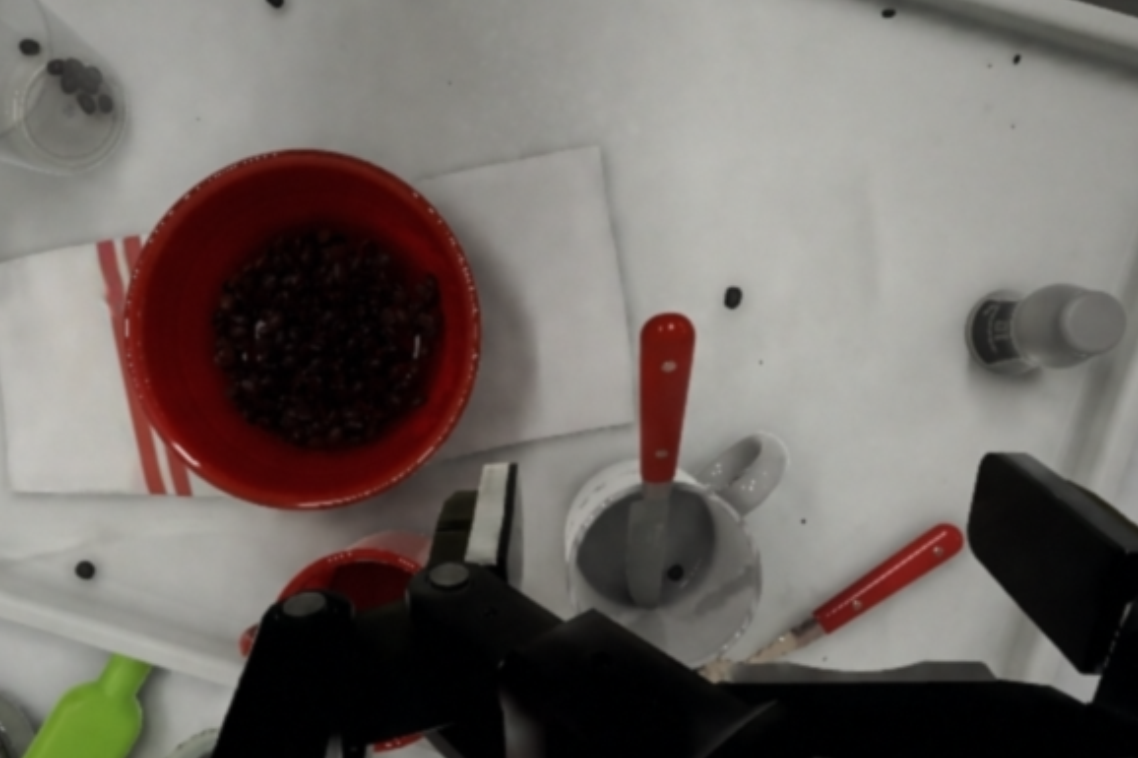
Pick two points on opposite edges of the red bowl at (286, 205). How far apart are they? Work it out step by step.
Actual span: about 16.4 cm
Opposite edges: (303, 149), (303, 509)
Span in the image = 509 - 149 = 360 px
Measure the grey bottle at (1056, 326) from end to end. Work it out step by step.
Actual span: about 7.5 cm
Opposite edges: (965, 336), (1125, 319)
Span in the image = sqrt((1125 - 965)^2 + (336 - 319)^2) = 161 px
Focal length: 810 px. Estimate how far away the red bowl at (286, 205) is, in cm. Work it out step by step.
Distance from the camera = focal length * actual span / span in the image = 810 * 16.4 / 360 = 36.9 cm
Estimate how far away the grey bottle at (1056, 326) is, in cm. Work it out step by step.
Distance from the camera = focal length * actual span / span in the image = 810 * 7.5 / 161 = 37.7 cm
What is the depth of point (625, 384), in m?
0.423
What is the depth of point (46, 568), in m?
0.441
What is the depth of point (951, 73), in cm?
41.6
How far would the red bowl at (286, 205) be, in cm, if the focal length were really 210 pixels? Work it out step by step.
Distance from the camera = focal length * actual span / span in the image = 210 * 16.4 / 360 = 9.6 cm
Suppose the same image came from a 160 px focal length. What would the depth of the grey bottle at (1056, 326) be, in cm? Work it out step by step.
Distance from the camera = focal length * actual span / span in the image = 160 * 7.5 / 161 = 7.5 cm
